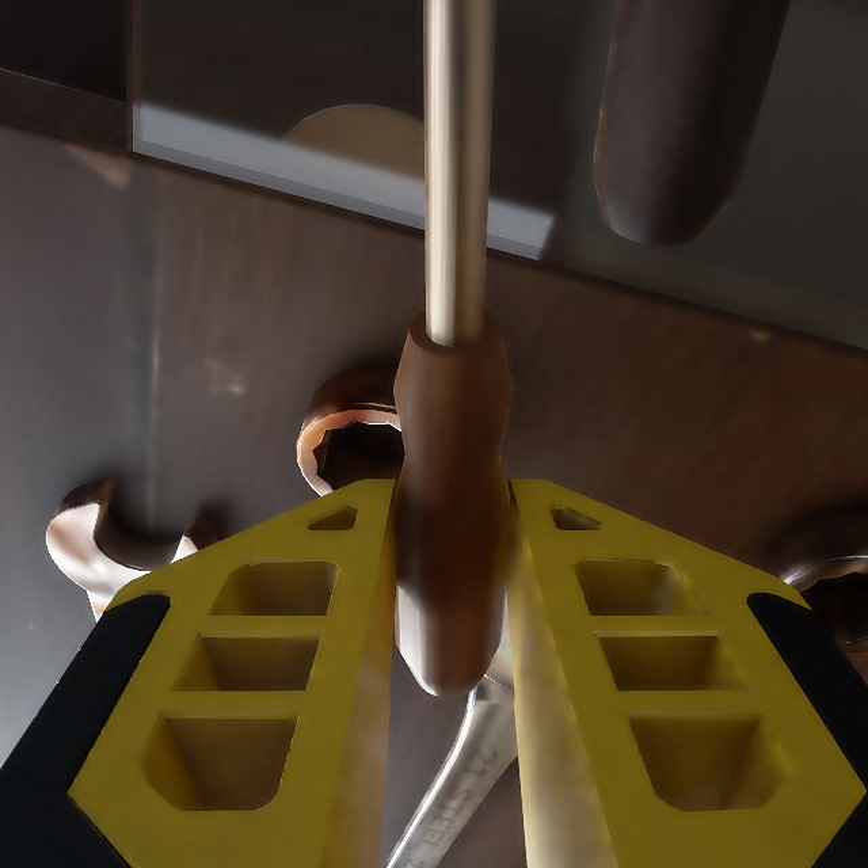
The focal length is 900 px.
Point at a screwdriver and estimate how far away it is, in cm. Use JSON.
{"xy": [434, 639], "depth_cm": 12.0}
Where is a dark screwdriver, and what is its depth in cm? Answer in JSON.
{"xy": [663, 170], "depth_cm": 10.8}
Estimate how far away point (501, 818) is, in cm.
28.1
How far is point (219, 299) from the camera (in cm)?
15.4
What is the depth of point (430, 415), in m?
0.095
